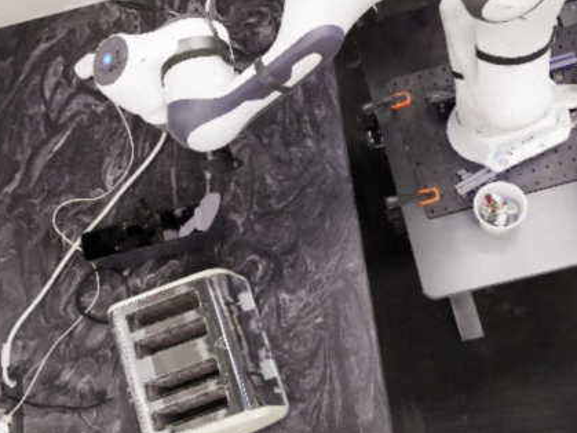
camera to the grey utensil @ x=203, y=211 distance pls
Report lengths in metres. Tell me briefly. Roughly 1.41 m from the viewpoint.
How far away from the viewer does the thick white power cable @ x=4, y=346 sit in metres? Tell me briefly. The camera is 1.51 m from the thick white power cable @ x=4, y=346.
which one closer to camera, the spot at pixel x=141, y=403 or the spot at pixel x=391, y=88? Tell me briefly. The spot at pixel x=141, y=403 is closer to the camera.
